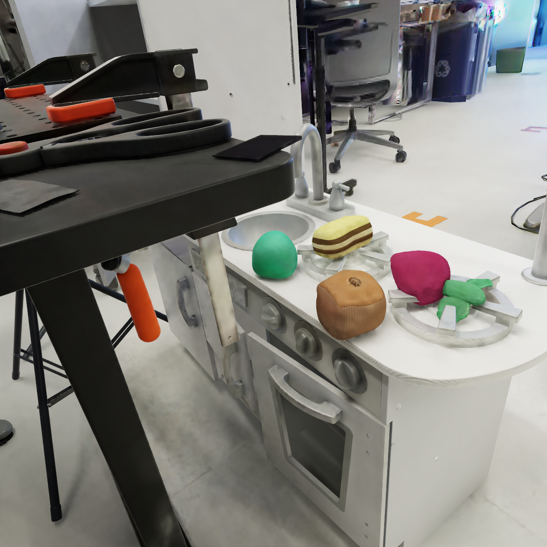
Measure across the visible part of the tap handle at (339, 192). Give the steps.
True size ≈ 4.7 cm
Edge pixels: (336, 209), (341, 182)
Size in the image = √((341 − 336)² + (209 − 182)²) = 27 px
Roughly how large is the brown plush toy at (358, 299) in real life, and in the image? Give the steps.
True size ≈ 7.8 cm
Edge pixels: (317, 314), (383, 291)
Size in the image = √((383 − 317)² + (314 − 291)²) = 70 px
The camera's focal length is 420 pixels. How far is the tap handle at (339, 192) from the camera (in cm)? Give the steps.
Distance from the camera = focal length × true size ÷ size in the image = 420 × 4.7 ÷ 27 = 73.1 cm
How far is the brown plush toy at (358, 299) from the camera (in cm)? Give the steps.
Distance from the camera = focal length × true size ÷ size in the image = 420 × 7.8 ÷ 70 = 46.8 cm
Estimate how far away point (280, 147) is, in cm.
19.9
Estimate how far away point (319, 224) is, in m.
0.74
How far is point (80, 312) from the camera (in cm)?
41.2
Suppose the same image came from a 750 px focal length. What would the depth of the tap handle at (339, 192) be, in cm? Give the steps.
Distance from the camera = focal length × true size ÷ size in the image = 750 × 4.7 ÷ 27 = 130.6 cm
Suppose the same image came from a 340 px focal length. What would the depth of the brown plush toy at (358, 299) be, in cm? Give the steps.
Distance from the camera = focal length × true size ÷ size in the image = 340 × 7.8 ÷ 70 = 37.9 cm
